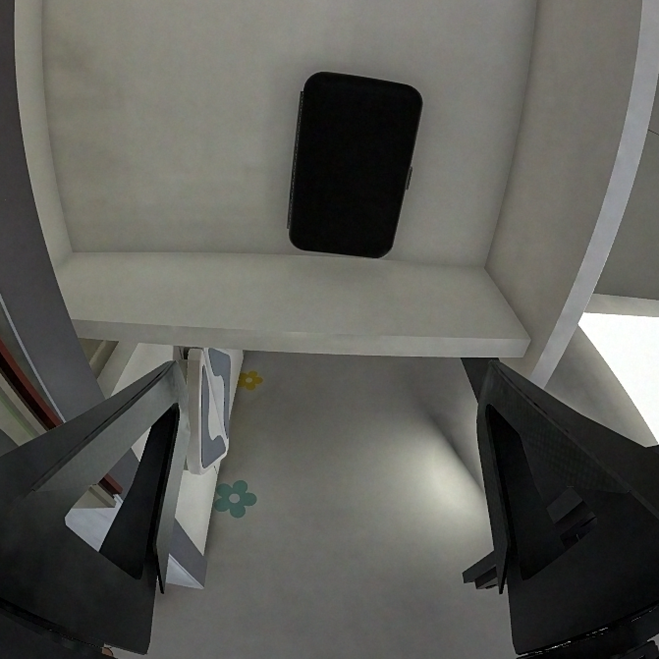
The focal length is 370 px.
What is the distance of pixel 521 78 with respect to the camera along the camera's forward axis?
16.9 centimetres

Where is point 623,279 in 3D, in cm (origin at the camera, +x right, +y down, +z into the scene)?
(92.3, -14.5, 91.2)

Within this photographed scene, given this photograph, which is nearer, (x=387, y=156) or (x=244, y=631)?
(x=387, y=156)

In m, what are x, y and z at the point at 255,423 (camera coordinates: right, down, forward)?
(-0.111, 0.143, 0.546)

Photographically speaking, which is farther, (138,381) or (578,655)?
(138,381)

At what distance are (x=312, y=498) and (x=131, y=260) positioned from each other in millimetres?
368

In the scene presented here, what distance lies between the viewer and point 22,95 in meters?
0.142

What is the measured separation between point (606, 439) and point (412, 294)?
0.168 metres

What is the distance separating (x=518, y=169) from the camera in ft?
0.644

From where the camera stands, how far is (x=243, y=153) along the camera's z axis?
0.203 m

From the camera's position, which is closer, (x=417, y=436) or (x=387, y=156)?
(x=387, y=156)

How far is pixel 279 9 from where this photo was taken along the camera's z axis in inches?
5.87

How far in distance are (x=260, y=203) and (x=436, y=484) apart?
0.434 metres

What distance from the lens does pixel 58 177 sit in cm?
20.1

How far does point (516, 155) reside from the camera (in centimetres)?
19.7

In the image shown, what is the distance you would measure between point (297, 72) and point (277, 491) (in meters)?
0.460

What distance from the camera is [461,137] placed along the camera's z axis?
0.196 metres

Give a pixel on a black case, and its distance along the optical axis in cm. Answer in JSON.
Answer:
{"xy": [334, 212], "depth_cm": 20.7}
